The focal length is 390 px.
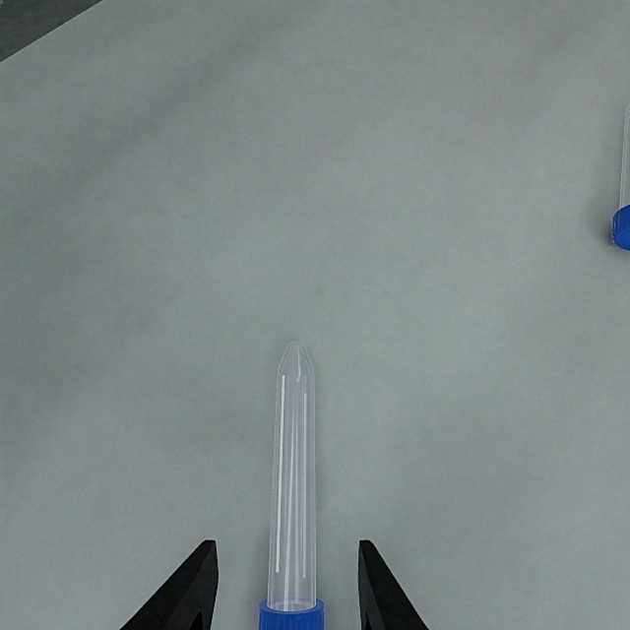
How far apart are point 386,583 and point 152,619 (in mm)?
46

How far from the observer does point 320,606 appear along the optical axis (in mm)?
124

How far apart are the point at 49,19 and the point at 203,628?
1.996 metres

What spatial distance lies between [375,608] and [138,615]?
4.5 centimetres

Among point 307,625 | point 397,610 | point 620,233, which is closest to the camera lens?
point 397,610

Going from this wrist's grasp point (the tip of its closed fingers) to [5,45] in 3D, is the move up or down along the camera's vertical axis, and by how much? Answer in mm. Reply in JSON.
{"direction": "up", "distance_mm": 1014}

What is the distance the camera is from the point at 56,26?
4.593 ft

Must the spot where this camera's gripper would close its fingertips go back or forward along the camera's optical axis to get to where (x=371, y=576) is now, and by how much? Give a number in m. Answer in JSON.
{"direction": "back", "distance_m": 0.020}

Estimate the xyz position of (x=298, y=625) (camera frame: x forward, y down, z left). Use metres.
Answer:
(0.116, 0.093, 0.005)

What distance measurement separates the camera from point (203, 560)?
0.298ft

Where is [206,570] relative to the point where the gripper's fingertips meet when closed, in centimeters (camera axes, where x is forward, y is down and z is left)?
(-1.1, -0.4, 1.9)

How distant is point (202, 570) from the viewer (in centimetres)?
9.0

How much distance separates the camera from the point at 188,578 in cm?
8.3

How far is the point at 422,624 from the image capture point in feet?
0.228

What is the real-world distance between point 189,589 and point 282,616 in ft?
0.169

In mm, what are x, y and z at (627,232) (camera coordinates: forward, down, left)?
(178, -38, -144)

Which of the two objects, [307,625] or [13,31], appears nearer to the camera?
[307,625]

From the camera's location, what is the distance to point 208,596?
95mm

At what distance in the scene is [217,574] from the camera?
103 mm

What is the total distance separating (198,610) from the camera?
8.7 centimetres

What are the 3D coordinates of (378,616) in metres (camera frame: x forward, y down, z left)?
(0.074, 0.058, -0.012)

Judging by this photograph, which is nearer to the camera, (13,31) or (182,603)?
(182,603)

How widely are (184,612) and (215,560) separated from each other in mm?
23

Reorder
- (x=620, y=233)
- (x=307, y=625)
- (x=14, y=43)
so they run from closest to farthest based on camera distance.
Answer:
1. (x=307, y=625)
2. (x=620, y=233)
3. (x=14, y=43)

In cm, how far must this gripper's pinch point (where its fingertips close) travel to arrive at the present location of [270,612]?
3.0

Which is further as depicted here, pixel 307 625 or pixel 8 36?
pixel 8 36
